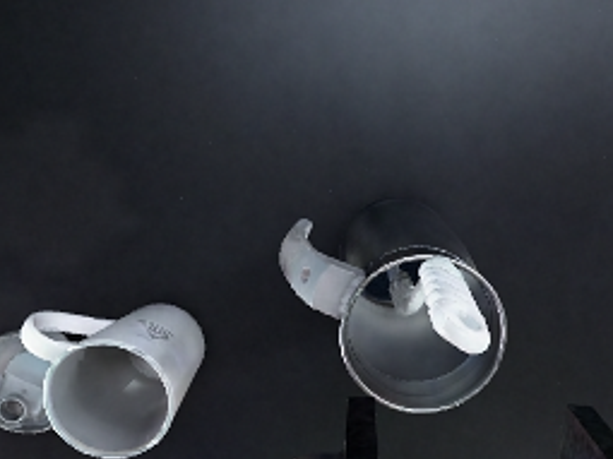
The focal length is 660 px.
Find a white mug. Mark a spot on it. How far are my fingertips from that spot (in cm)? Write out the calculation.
Where the fingertips would meet: at (465, 430), depth ≈ 17.5 cm
White mug: at (157, 347), depth ≈ 45.4 cm
Ahead = object depth − fingertip depth = 45.4 − 17.5 = 27.9 cm
Right of the fingertips ≈ -18.4 cm
Down from the fingertips ≈ -0.7 cm
Distance = √(ahead² + right² + down²) = √(27.9² + (-18.4)² + (-0.7)²) = 33.4 cm
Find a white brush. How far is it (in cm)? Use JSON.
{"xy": [450, 289], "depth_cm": 24.7}
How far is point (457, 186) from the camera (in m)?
0.539
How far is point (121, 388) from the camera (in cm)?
52.4
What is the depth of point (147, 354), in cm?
43.3
